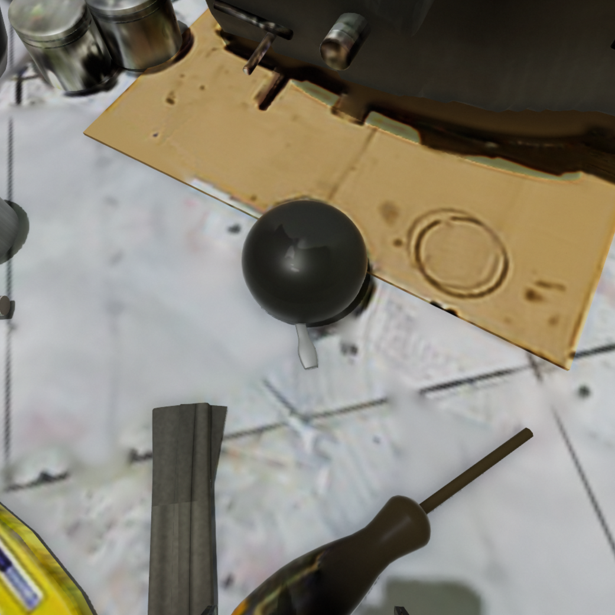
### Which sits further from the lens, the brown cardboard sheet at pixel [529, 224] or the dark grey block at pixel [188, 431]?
the brown cardboard sheet

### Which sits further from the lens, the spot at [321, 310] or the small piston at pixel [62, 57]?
the small piston at pixel [62, 57]

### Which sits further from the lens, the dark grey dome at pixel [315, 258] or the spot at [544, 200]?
the spot at [544, 200]

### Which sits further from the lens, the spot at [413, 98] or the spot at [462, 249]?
the spot at [413, 98]

